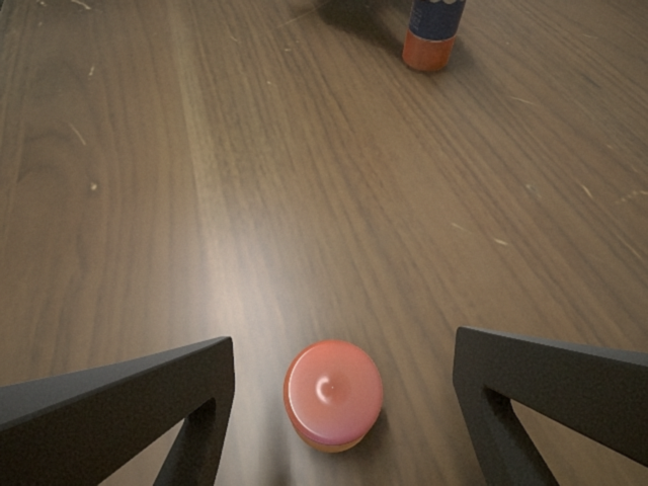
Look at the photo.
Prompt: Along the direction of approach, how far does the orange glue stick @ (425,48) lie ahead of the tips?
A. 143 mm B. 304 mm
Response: A

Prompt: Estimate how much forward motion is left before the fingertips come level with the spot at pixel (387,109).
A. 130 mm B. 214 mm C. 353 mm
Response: A

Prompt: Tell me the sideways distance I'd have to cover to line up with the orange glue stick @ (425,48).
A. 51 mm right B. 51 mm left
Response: A

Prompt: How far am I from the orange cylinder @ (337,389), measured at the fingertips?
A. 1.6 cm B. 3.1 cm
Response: A

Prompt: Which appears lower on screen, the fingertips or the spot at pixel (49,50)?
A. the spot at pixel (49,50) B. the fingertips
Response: B

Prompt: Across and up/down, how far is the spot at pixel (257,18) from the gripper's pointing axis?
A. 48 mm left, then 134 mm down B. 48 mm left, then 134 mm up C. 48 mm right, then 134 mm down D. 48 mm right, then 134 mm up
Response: B

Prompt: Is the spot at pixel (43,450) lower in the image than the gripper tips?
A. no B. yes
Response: B

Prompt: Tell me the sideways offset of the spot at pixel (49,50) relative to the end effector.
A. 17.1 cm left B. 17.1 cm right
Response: A

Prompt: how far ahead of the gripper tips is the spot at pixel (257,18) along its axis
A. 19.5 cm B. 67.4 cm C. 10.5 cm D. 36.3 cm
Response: A

